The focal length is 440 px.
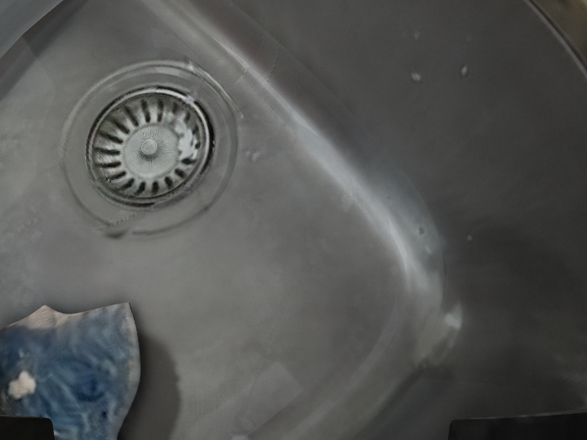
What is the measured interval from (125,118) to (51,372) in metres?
0.170

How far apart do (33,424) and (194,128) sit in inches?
9.12

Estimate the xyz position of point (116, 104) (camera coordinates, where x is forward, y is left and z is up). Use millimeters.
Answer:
(272, 116, 79)

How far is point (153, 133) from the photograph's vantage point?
28.2 cm

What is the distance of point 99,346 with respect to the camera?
218mm

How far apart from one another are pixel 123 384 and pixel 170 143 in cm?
15.5

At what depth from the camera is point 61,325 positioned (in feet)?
0.723

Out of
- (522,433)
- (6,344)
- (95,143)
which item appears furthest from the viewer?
(95,143)

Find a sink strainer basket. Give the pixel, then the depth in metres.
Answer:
(123, 155), 0.277 metres

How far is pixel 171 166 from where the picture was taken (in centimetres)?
27.9

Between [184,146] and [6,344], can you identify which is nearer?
[6,344]

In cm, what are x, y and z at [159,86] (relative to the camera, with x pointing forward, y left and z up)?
(27.7, 8.7, 9.0)

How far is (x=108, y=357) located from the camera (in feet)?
0.712

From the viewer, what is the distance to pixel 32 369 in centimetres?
20.2

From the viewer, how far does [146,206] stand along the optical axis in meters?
0.258

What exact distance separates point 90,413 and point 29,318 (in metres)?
0.065

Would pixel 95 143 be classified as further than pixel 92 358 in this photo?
Yes

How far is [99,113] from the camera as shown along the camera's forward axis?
26.8 centimetres
